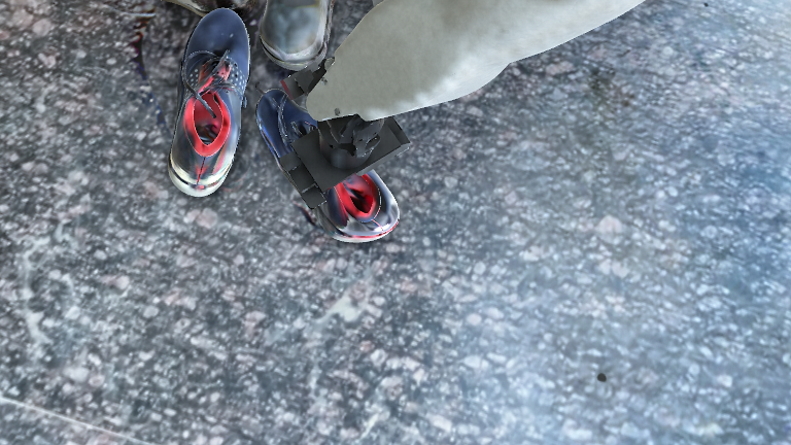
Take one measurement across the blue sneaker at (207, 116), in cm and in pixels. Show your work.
True size: about 24.7 cm
Opposite edges: (197, 196), (223, 8)
Size in the image = sqrt((223 - 197)^2 + (196 - 8)^2) = 190 px
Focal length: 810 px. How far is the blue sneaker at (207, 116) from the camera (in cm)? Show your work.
Distance from the camera = focal length * true size / size in the image = 810 * 24.7 / 190 = 105.3 cm
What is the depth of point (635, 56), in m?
1.144
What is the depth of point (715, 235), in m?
1.088
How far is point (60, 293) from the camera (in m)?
0.984
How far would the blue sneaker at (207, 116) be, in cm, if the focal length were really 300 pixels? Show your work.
Distance from the camera = focal length * true size / size in the image = 300 * 24.7 / 190 = 39.0 cm
